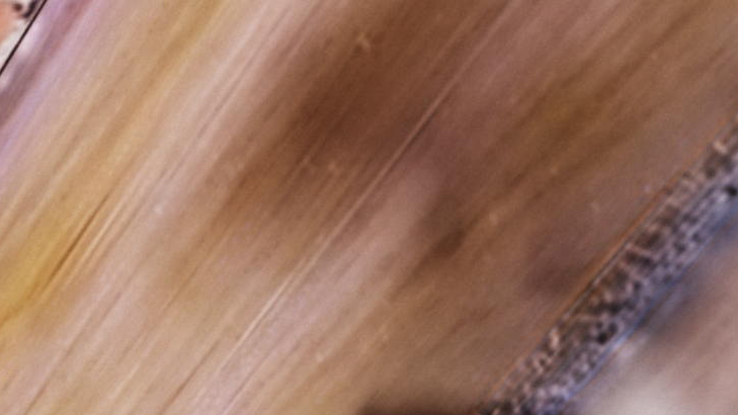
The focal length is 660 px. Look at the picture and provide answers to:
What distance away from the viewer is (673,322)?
23.1 cm

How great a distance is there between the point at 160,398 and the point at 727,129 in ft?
0.822

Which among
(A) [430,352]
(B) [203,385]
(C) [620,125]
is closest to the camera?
(C) [620,125]

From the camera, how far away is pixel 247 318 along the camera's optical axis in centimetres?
27.9

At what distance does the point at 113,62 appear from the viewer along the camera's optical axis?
294 millimetres

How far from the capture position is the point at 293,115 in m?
0.270

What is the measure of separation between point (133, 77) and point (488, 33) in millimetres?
156

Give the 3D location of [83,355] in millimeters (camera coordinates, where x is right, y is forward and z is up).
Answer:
(-130, 304, -67)

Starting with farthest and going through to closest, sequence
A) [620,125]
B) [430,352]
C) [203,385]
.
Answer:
1. [203,385]
2. [430,352]
3. [620,125]

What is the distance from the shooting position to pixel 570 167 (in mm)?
239

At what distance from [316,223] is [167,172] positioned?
0.072 meters

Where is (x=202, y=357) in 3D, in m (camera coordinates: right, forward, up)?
(-0.071, 0.286, -0.064)

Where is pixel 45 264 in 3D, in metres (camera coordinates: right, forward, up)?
(-0.150, 0.308, -0.026)

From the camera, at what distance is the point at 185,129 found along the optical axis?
0.284 metres

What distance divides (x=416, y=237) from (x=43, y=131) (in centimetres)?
18.2

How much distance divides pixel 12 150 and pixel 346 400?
19.5 cm

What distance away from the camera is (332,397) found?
0.269 metres

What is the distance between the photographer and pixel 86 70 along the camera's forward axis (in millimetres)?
298

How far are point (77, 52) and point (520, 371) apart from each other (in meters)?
0.236

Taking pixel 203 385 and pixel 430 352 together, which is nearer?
pixel 430 352

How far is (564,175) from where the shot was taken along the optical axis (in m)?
0.240
